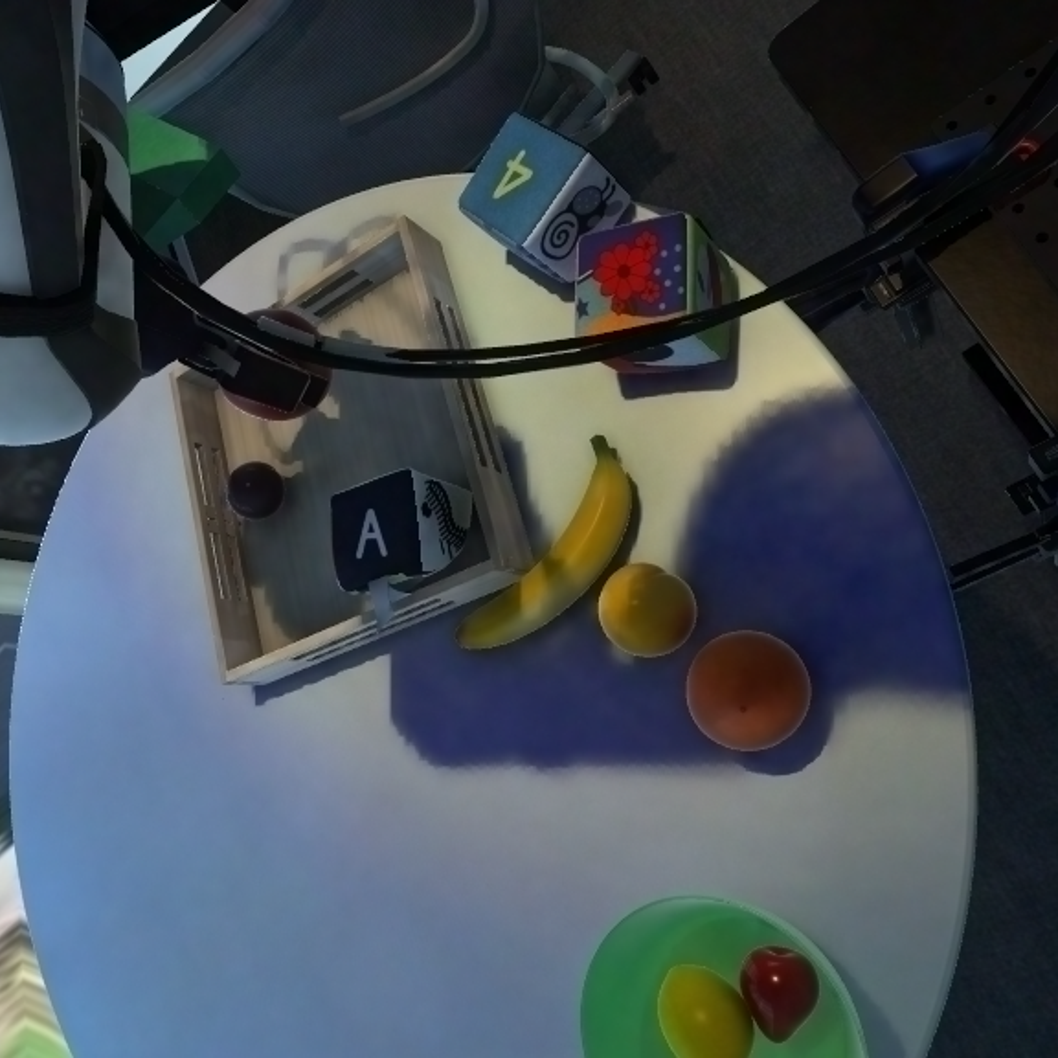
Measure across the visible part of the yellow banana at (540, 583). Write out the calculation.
True span ≈ 15.3 cm
Opposite edges: (496, 646), (622, 469)
Span in the image = √((622 - 496)² + (646 - 469)²) = 217 px
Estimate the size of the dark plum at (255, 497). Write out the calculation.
True span ≈ 5.0 cm
Opposite edges: (255, 461), (255, 519)
Span in the image = 519 - 461 = 58 px
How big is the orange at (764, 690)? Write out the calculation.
True span ≈ 6.7 cm
Opposite edges: (686, 690), (810, 690)
Span in the image = 810 - 686 = 124 px
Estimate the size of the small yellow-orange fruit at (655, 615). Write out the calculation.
True span ≈ 6.1 cm
Opposite edges: (602, 589), (690, 633)
Span in the image = √((690 - 602)² + (633 - 589)²) = 98 px
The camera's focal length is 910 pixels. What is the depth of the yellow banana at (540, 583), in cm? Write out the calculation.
Distance from the camera = focal length · true span / span in the image = 910 · 15.3 / 217 = 64.2 cm
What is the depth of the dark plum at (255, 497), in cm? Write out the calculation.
Distance from the camera = focal length · true span / span in the image = 910 · 5.0 / 58 = 78.4 cm
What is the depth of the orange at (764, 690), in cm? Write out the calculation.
Distance from the camera = focal length · true span / span in the image = 910 · 6.7 / 124 = 49.2 cm
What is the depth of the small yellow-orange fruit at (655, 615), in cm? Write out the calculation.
Distance from the camera = focal length · true span / span in the image = 910 · 6.1 / 98 = 56.6 cm
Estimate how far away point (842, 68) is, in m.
0.668
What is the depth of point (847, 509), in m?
0.557
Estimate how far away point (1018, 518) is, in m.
1.412
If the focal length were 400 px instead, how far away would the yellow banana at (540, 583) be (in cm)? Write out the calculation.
Distance from the camera = focal length · true span / span in the image = 400 · 15.3 / 217 = 28.2 cm
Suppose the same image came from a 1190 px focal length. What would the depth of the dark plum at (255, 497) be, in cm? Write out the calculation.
Distance from the camera = focal length · true span / span in the image = 1190 · 5.0 / 58 = 102.6 cm
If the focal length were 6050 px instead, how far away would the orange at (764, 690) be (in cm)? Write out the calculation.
Distance from the camera = focal length · true span / span in the image = 6050 · 6.7 / 124 = 326.9 cm
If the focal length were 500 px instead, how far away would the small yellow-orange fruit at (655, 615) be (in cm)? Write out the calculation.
Distance from the camera = focal length · true span / span in the image = 500 · 6.1 / 98 = 31.1 cm
